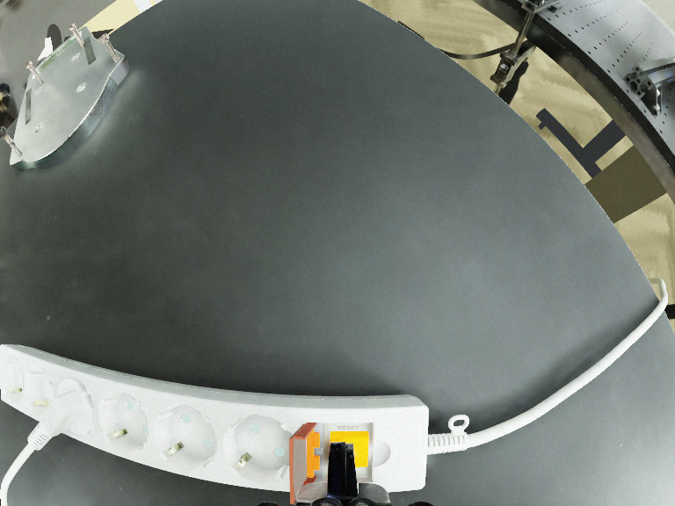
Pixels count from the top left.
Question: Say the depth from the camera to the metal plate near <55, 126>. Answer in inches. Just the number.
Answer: 8.6

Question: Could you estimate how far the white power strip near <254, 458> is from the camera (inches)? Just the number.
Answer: 5.7

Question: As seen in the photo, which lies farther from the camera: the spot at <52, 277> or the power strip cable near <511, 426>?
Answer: spot at <52, 277>

